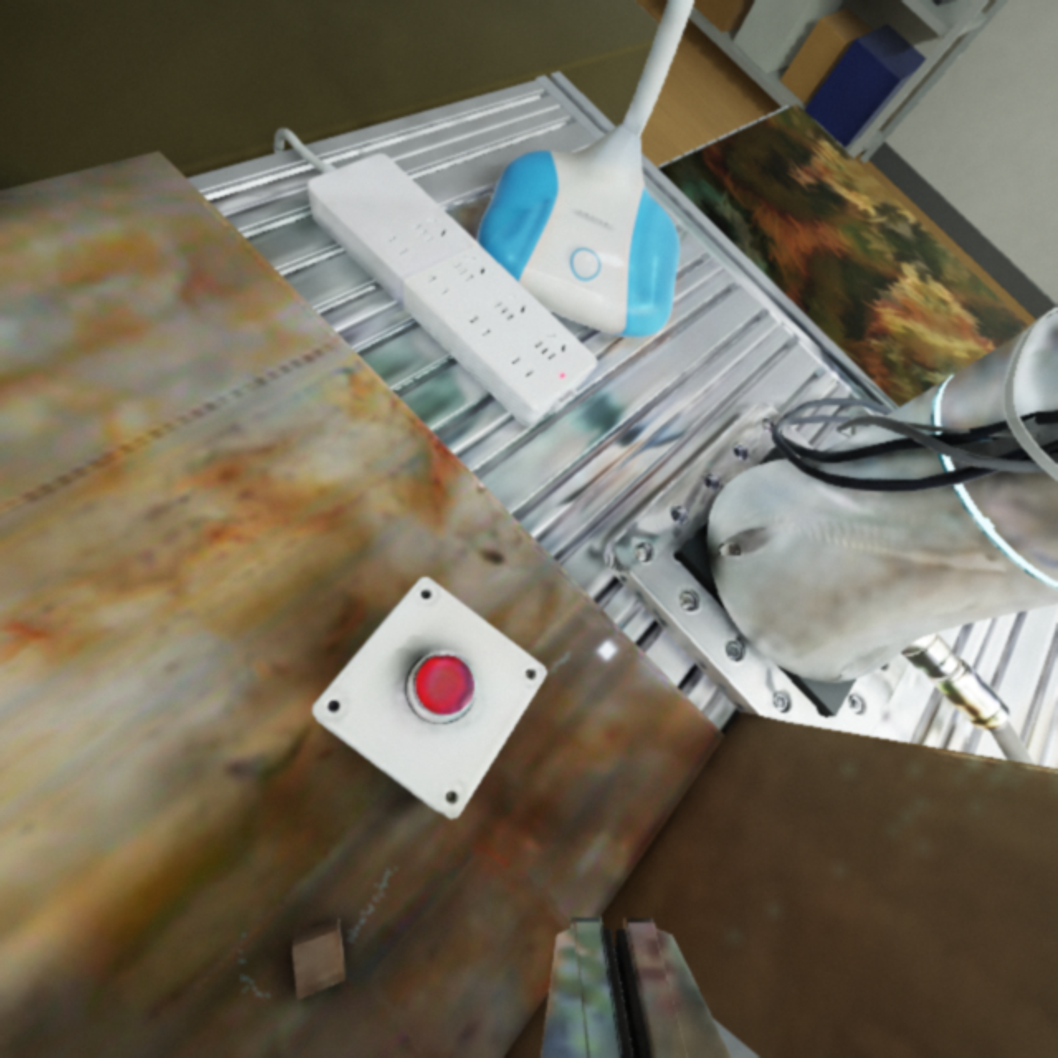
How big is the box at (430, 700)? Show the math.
True size ~ 7.3 cm
Endpoints: (379, 768), (489, 624)
Size in pixels = sqrt((489 - 379)**2 + (768 - 624)**2) = 181 px
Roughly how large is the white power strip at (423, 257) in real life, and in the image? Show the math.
True size ~ 24.6 cm
Endpoints: (327, 163), (569, 401)
Size in pixels = sqrt((569 - 327)**2 + (401 - 163)**2) = 339 px
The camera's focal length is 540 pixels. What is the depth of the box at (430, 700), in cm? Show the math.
Distance from the camera = focal length * true size / size in pixels = 540 * 7.3 / 181 = 21.8 cm
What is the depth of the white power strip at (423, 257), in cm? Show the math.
Distance from the camera = focal length * true size / size in pixels = 540 * 24.6 / 339 = 39.2 cm
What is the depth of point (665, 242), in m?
0.462
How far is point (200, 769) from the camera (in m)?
0.265
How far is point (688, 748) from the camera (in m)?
0.345
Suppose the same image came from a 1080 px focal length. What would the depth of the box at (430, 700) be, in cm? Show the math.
Distance from the camera = focal length * true size / size in pixels = 1080 * 7.3 / 181 = 43.6 cm
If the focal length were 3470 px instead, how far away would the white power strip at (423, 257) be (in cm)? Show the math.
Distance from the camera = focal length * true size / size in pixels = 3470 * 24.6 / 339 = 251.8 cm
